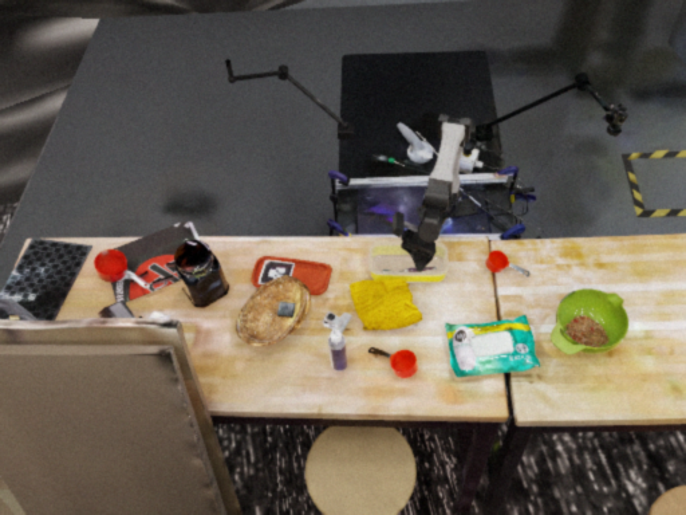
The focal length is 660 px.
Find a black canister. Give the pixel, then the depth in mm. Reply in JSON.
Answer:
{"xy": [189, 264], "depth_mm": 1858}

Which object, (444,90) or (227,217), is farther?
(227,217)

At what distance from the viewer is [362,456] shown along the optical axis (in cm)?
199.9

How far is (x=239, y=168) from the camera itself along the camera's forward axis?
369.3cm

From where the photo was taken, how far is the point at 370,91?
2652 mm

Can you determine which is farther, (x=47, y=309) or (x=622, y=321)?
(x=47, y=309)

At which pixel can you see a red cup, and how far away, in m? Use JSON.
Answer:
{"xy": [402, 361], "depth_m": 1.831}

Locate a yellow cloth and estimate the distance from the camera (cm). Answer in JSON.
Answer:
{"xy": [379, 299], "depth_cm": 188.3}

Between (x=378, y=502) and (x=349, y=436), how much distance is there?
0.715ft

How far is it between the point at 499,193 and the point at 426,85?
0.621 meters

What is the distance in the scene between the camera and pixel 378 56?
2774mm

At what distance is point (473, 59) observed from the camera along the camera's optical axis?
273.4 cm

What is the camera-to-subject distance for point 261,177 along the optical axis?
3.638 m

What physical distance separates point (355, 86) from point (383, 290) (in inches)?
42.26

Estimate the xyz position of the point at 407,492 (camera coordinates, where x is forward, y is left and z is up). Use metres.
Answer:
(1.926, -0.191, -0.691)

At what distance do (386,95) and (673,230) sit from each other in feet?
5.414

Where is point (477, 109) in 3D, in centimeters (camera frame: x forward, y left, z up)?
(256.4, -52.6, 57.9)

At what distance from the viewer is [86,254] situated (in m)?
2.125

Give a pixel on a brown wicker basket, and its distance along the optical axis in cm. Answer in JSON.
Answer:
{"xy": [300, 297], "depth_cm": 192.3}

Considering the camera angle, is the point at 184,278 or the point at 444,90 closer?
the point at 184,278

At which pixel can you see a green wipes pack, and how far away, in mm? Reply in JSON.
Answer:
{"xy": [507, 338], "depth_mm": 1808}

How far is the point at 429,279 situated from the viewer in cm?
196.0
